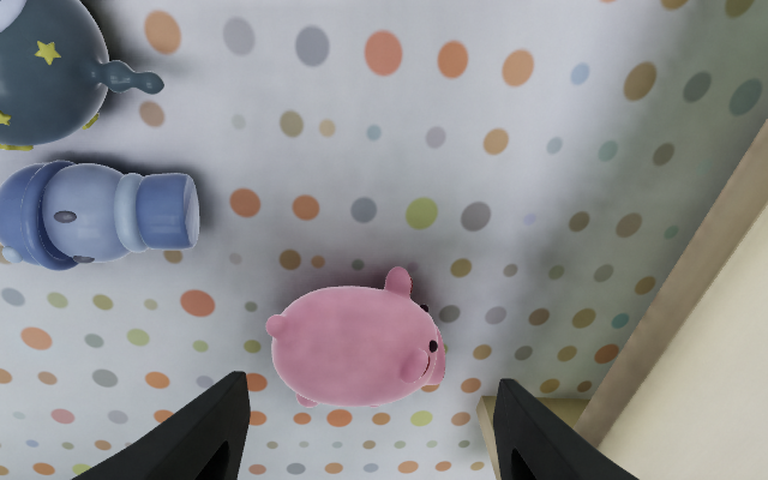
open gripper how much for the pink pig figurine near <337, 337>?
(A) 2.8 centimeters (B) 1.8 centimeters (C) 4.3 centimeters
C
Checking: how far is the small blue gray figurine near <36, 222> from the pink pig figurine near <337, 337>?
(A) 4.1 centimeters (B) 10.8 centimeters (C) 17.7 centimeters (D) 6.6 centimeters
D
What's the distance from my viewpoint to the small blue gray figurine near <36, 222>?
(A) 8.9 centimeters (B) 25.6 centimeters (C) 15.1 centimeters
A
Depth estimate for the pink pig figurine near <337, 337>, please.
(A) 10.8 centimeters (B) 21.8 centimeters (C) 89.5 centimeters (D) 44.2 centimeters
A
